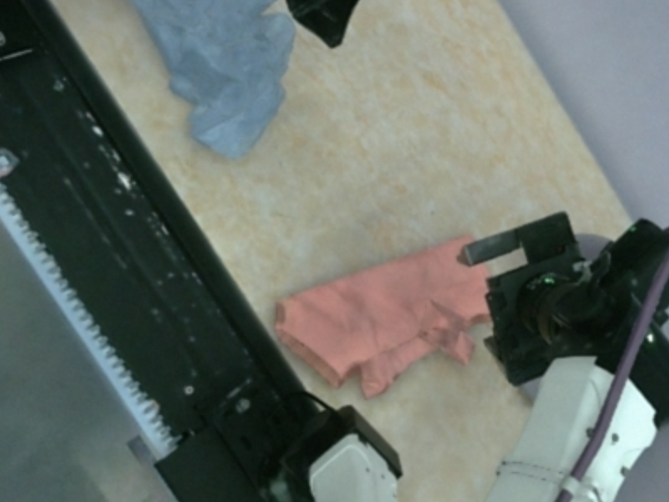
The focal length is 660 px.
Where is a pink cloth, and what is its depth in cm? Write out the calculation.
Position in the image: (363, 338)
Edge pixels: (370, 267), (405, 369)
Size in pixels = √((405 − 370)² + (369 − 267)²) = 108 px
Physical size ≈ 13.3 cm
Depth = focal length × physical size ÷ size in pixels = 660 × 13.3 ÷ 108 = 81.3 cm
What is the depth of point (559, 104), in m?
1.199
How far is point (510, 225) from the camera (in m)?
1.030
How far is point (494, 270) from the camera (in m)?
0.979
